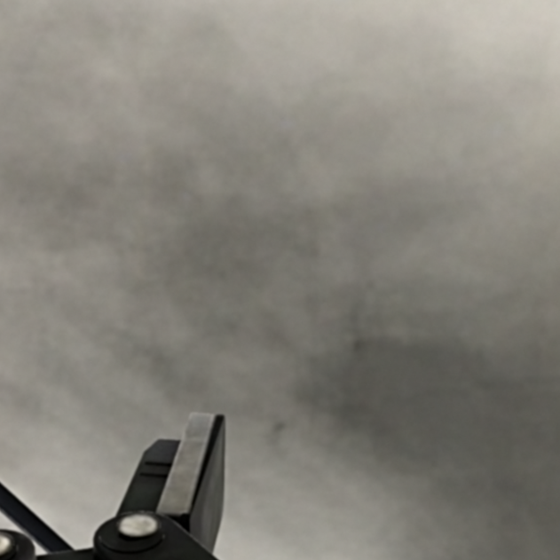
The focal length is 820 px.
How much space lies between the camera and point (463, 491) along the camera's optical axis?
0.952 ft

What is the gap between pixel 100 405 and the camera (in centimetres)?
28.4

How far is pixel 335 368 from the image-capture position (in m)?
0.278

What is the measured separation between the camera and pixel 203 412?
0.284m

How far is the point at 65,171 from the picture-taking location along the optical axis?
0.857 ft

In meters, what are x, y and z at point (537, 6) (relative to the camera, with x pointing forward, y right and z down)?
(0.245, 0.075, -0.080)

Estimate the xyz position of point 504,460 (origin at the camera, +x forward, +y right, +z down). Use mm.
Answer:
(287, 79, 63)

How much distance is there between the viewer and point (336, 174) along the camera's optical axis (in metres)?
0.260

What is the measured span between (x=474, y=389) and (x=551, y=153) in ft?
0.268

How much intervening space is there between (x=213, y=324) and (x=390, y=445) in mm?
75

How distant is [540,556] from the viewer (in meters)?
0.297

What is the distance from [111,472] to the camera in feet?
0.954

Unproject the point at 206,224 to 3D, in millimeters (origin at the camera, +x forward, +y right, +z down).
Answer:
(265, -24, -18)

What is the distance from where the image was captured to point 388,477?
0.949 ft

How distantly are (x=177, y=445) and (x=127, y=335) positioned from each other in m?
0.135
